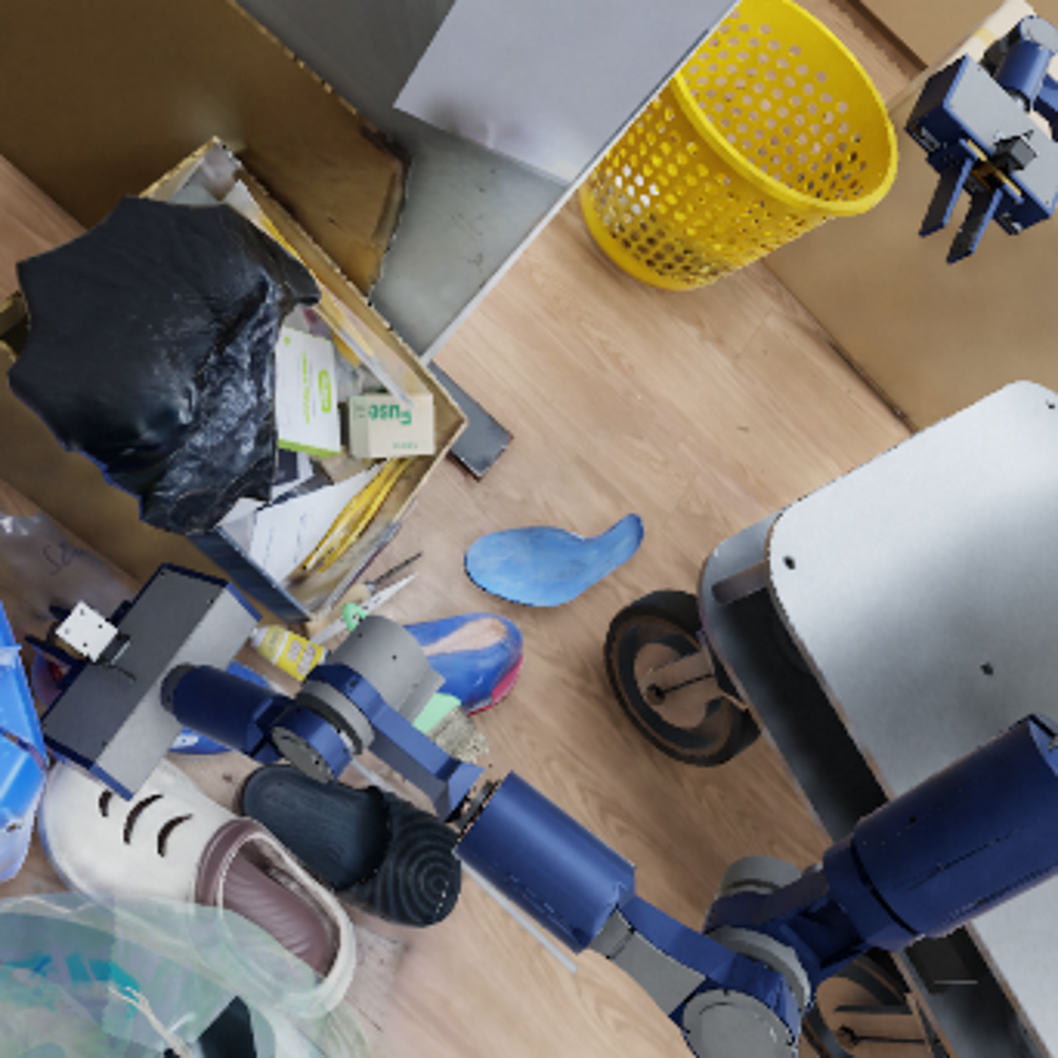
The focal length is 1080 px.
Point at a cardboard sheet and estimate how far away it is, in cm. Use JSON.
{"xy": [156, 35], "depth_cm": 90.1}
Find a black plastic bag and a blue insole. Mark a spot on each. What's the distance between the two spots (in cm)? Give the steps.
Black plastic bag: at (190, 378), depth ≈ 70.4 cm
Blue insole: at (508, 558), depth ≈ 117.1 cm
Difference across the image ≈ 30.7 cm
Depth difference = 117.1 − 70.4 = 46.7 cm
Distance = √(difference across the image² + depth difference²) = √(30.7² + 46.7²) = 55.9 cm
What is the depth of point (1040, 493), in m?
1.026
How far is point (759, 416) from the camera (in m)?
1.456
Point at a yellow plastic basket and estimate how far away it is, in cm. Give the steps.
Position in the image: (709, 227)
Opposite edges: (645, 284), (850, 55)
Size in the image = √((850 − 645)² + (284 − 55)²) = 307 px
Real size ≈ 39.1 cm
Depth = focal length × real size / size in the image = 1080 × 39.1 / 307 = 137.6 cm
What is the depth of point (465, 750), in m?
1.016
